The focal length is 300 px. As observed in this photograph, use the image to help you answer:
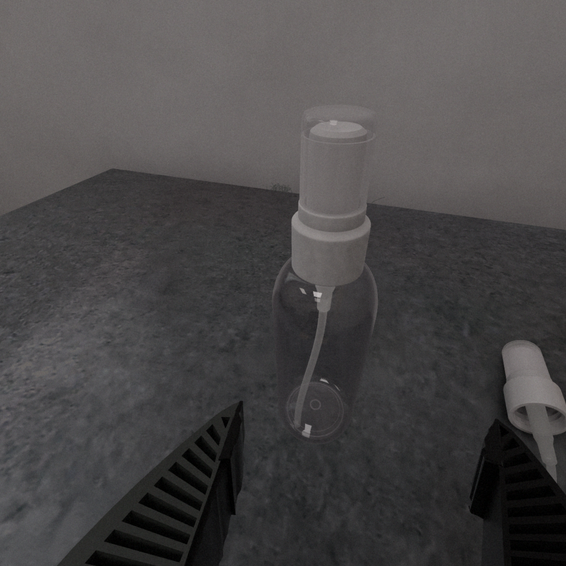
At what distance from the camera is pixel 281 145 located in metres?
0.343

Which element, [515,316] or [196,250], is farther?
[196,250]

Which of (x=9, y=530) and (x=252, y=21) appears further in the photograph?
(x=252, y=21)

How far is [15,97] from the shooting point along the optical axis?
437mm

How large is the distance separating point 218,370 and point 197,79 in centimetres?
31.8

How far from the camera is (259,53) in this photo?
296 mm

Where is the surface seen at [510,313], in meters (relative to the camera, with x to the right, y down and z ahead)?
(0.158, 0.021, 0.207)

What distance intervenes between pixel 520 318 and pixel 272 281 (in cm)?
17.6

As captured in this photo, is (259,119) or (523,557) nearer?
(523,557)

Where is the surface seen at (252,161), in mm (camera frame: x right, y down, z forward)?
(-37, -147, 368)

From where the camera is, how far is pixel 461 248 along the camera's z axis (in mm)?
271

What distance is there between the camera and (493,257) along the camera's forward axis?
0.259 meters

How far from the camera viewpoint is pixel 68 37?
0.356 meters

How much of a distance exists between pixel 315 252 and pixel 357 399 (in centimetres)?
10.9

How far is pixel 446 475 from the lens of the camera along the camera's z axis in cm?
13.3

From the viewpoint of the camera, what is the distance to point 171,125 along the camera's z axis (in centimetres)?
37.7

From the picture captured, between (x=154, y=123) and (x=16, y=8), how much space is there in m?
0.189
